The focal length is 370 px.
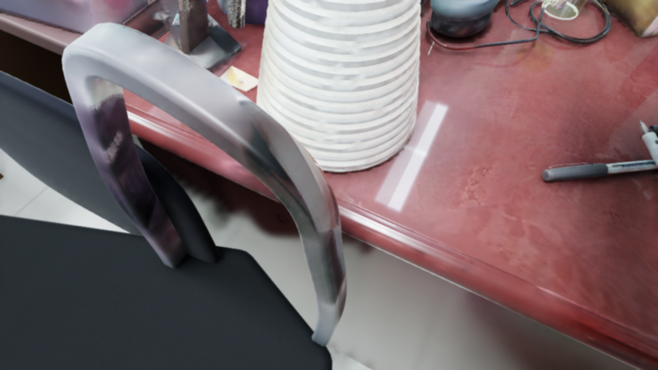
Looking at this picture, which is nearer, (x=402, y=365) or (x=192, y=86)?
(x=192, y=86)

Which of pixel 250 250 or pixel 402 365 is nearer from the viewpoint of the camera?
pixel 250 250

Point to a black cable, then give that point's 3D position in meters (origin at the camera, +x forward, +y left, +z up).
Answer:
(551,31), at (0.470, -0.280, 0.194)

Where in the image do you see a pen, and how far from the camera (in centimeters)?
[647,135], 35.5 centimeters

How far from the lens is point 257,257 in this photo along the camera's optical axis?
0.63 meters

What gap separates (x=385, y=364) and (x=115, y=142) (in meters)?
0.70

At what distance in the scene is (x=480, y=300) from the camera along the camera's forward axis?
38.1 centimetres

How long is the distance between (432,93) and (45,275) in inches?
22.30

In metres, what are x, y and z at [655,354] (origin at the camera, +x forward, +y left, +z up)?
(0.264, -0.232, -0.120)

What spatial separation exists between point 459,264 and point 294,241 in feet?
0.82

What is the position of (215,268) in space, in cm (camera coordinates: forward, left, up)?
(52.8, 16.1, -11.9)

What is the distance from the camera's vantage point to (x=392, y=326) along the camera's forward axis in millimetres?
572

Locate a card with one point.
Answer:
(241, 81)

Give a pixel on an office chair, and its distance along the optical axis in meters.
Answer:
(200,314), 0.492 meters

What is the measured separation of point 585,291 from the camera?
0.29 metres

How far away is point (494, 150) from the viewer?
14.37 inches

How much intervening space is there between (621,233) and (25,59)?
31.13 inches

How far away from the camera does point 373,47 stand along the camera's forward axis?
0.853 ft

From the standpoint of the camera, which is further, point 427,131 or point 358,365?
point 358,365

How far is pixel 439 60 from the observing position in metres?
0.44

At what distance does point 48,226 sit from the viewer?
1.834 ft
